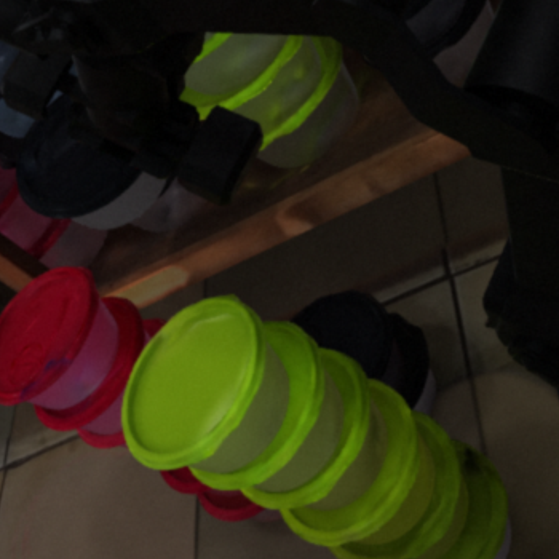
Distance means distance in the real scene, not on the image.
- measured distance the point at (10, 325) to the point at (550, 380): 22 in
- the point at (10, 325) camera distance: 41 in
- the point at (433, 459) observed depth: 38 in
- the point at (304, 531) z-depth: 36 in
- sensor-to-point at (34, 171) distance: 34 in
